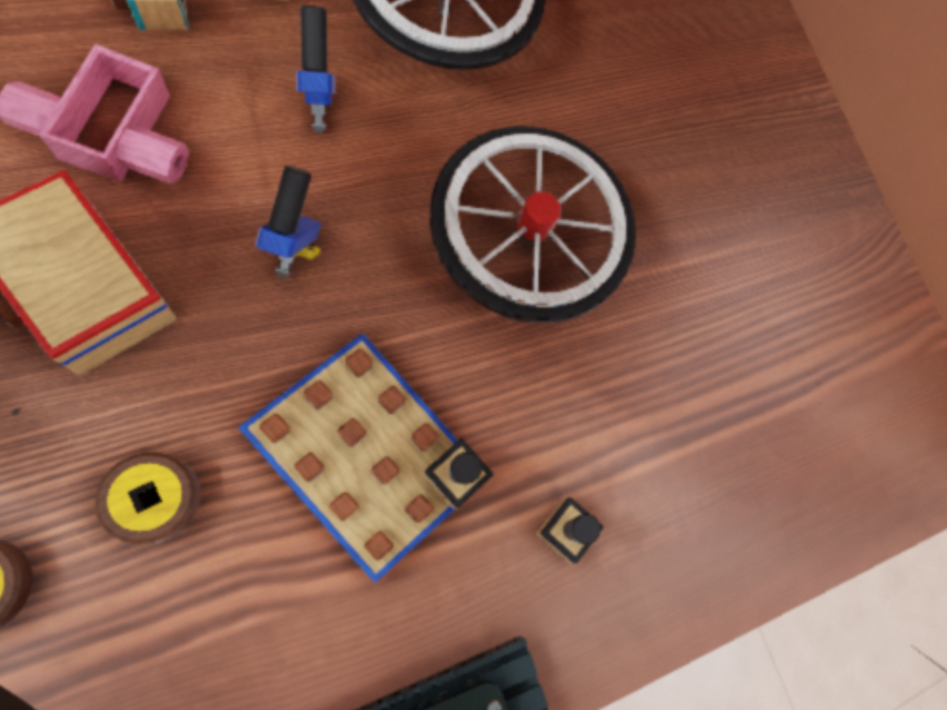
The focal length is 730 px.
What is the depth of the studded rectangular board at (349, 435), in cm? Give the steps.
Actual size ≈ 12.7 cm
Edge pixels: (300, 379), (432, 530)
Size in the image = sqrt((432 - 300)^2 + (530 - 379)^2) = 201 px
Distance = focal length * actual size / size in the image = 730 * 12.7 / 201 = 46.1 cm
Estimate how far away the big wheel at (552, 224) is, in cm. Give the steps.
Actual size ≈ 14.8 cm
Edge pixels: (430, 224), (635, 224)
Size in the image = 635 - 430 = 205 px
Distance = focal length * actual size / size in the image = 730 * 14.8 / 205 = 52.7 cm
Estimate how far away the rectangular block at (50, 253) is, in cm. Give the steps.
Actual size ≈ 9.7 cm
Edge pixels: (8, 196), (110, 334)
Size in the image = sqrt((110 - 8)^2 + (334 - 196)^2) = 172 px
Distance = focal length * actual size / size in the image = 730 * 9.7 / 172 = 41.2 cm
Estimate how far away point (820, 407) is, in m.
0.58
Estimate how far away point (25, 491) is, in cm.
42.2
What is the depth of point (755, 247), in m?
0.61
